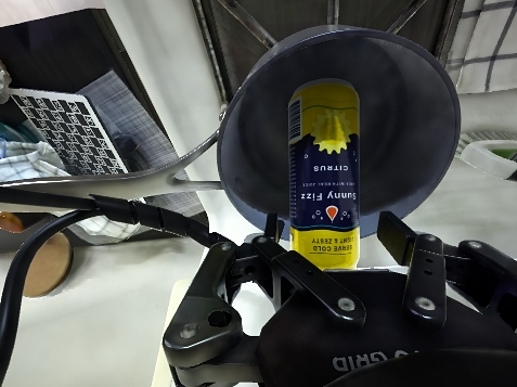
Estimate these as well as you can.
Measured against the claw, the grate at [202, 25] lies left.
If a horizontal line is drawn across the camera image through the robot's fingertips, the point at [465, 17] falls above it.
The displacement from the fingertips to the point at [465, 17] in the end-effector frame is 0.123m to the right, 0.151m up and 0.084m forward.
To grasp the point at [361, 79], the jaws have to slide right.
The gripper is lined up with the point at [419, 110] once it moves 0.075m to the right and 0.078m up.
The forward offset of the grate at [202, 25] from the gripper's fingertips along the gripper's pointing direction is 0.087m.
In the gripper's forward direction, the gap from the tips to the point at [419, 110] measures 0.037m.
